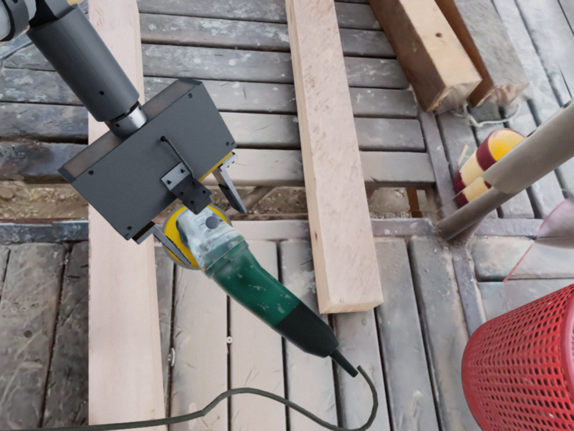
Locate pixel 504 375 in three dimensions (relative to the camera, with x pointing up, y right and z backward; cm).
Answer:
(-19.1, 26.0, -48.3)

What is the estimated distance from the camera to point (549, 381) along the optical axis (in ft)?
1.334

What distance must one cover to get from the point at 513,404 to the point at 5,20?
60.3 centimetres

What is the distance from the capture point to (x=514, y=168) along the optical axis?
48.2 cm

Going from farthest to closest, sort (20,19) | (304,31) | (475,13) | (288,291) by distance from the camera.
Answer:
(475,13) → (304,31) → (288,291) → (20,19)

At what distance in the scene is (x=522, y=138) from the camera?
0.631 meters

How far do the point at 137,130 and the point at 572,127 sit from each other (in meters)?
0.426

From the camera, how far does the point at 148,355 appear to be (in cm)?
46.5

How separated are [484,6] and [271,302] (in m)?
0.734

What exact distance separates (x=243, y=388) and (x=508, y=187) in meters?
0.412

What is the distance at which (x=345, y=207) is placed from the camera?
57.9 centimetres

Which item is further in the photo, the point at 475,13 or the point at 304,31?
the point at 475,13

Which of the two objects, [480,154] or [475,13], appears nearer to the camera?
[480,154]

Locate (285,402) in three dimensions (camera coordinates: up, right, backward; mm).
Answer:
(-237, -2, -514)

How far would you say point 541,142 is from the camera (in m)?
0.440

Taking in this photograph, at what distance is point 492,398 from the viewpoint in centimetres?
50.8

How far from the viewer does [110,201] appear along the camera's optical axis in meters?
0.381
